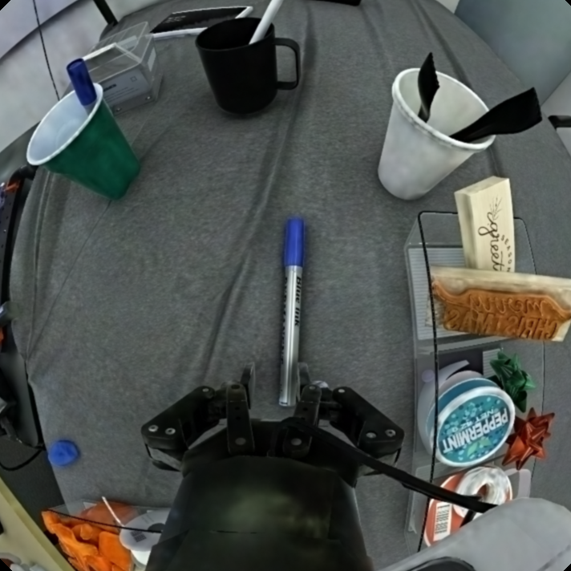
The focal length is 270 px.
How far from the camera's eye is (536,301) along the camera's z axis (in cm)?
14.2

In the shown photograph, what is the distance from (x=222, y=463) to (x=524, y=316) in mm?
221

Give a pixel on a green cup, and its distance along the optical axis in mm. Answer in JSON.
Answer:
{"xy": [67, 142], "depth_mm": 152}

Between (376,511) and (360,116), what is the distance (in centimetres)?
43.5

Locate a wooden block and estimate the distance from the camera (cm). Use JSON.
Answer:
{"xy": [530, 309], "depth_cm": 14.8}

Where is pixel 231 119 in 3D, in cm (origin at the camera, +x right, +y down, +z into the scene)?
(-6.6, -20.2, 28.7)

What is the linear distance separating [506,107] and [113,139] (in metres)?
0.333

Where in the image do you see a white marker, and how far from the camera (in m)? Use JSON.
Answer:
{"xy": [261, 32], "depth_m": 0.196}

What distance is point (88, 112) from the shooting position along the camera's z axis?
0.167m

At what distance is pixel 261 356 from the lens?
234 mm

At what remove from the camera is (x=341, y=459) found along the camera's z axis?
106mm

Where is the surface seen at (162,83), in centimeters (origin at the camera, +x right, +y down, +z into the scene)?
(-19.0, -31.1, 31.1)

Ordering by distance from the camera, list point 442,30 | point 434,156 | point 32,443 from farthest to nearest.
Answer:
1. point 442,30
2. point 32,443
3. point 434,156

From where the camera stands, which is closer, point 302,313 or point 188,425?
point 188,425

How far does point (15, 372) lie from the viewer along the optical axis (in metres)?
0.239

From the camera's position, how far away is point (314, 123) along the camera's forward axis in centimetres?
27.7

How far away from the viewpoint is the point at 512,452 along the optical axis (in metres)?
0.136

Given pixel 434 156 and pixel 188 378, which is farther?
pixel 188 378

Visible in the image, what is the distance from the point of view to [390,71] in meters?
0.292

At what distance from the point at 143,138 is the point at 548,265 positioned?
0.544 m
